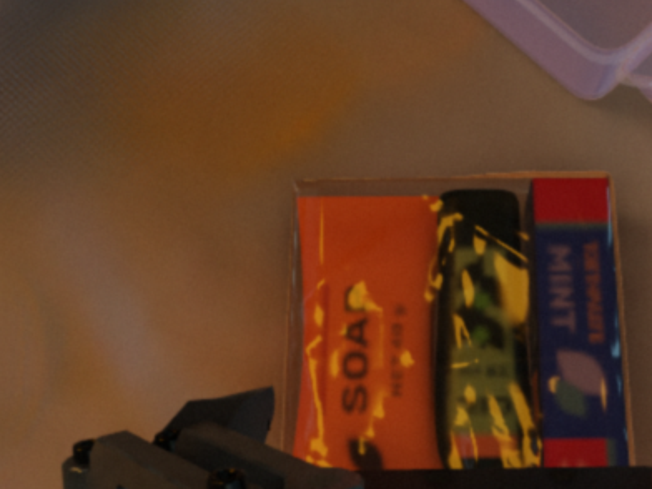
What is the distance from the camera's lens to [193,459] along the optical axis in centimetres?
14.7

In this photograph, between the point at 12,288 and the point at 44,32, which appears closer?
the point at 12,288

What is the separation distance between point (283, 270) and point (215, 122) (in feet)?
0.185

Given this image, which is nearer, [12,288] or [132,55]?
[12,288]

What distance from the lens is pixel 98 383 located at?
0.270 metres

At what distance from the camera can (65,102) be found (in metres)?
0.304

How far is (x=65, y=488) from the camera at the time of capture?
0.154 m

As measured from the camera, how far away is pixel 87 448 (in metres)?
0.154

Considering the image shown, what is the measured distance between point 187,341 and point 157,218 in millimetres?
42

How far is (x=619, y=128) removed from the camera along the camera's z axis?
0.277 m

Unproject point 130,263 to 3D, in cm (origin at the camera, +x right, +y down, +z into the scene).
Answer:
(-5.9, 0.6, 28.2)

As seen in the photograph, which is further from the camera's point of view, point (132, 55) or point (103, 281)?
point (132, 55)

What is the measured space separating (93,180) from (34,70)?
46 mm

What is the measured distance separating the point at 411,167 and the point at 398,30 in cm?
5.1

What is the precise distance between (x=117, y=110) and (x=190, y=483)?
7.78 inches

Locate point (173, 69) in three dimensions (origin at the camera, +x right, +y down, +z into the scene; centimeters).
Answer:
(-5.0, -5.8, 30.3)

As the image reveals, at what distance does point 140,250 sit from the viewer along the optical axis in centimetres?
28.3

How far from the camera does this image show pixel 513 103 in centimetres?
28.5

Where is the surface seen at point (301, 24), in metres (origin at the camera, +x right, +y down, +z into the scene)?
(-0.007, -0.074, 0.304)

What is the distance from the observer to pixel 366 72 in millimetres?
295
